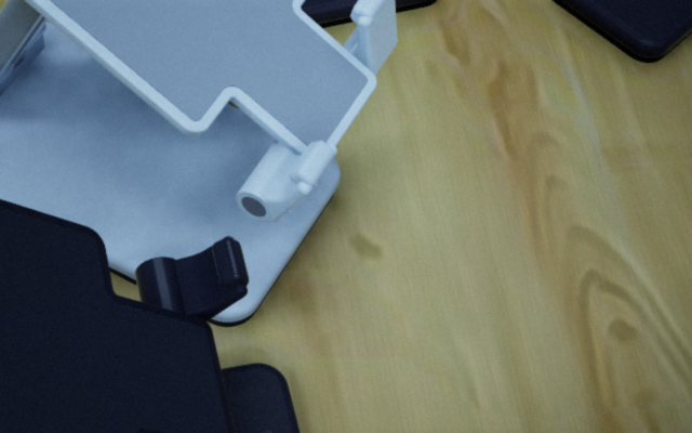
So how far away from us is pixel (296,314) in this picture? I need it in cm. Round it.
From the viewpoint of this photo, pixel (296,314) is 40 cm away.
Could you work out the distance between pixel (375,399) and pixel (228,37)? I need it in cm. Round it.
The 3D distance between pixel (375,399) and pixel (228,37) comes to 11 cm.
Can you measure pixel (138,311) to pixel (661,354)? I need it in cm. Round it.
The segment joining pixel (138,311) and pixel (661,354) has a length of 17 cm.
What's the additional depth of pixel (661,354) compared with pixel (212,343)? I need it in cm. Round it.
The front-to-back separation from pixel (212,343) back to pixel (661,354) is 9 cm.
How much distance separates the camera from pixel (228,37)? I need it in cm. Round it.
The camera sees pixel (228,37) at a depth of 34 cm.
